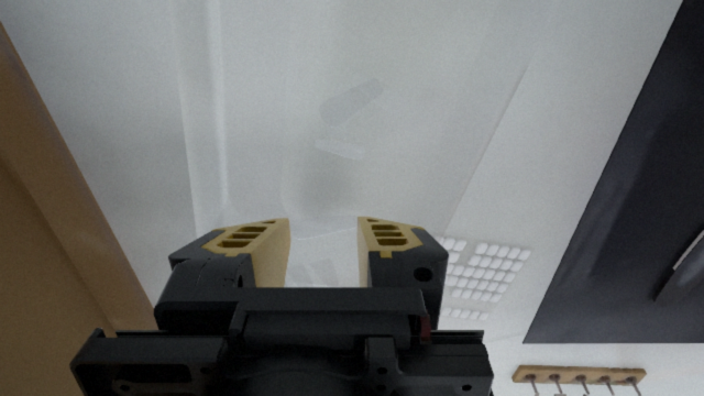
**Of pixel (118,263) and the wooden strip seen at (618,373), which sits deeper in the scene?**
The wooden strip seen at (618,373)

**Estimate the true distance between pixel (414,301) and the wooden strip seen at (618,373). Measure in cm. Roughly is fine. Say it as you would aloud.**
Thirty-six centimetres

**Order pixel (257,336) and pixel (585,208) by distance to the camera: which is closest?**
Pixel (257,336)

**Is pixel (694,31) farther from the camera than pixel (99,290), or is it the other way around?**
Pixel (99,290)

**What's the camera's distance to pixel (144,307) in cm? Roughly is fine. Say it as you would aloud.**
Thirty centimetres

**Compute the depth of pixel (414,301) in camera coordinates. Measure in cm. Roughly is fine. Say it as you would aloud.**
Ten centimetres

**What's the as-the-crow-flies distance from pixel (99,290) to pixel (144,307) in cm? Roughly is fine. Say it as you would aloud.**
Three centimetres

